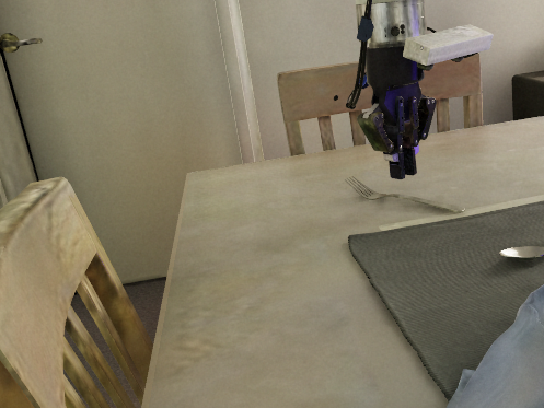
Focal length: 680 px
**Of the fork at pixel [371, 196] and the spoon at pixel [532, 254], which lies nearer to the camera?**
Between the fork at pixel [371, 196] and the spoon at pixel [532, 254], the lens is nearest to the spoon.

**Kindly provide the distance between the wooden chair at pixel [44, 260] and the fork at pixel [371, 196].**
The distance of the wooden chair at pixel [44, 260] from the fork at pixel [371, 196] is about 0.473 m.

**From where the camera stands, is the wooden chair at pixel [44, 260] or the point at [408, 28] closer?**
Of the wooden chair at pixel [44, 260] and the point at [408, 28], the lower depth value goes to the wooden chair at pixel [44, 260].

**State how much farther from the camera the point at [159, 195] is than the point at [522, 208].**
Compared with the point at [522, 208], the point at [159, 195] is farther from the lens by 1.876 m.

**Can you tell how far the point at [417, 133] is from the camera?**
As far as I can tell, the point at [417, 133] is 0.896 m from the camera.

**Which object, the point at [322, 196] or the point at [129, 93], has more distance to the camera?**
Measured from the camera, the farther of the point at [322, 196] and the point at [129, 93] is the point at [129, 93].

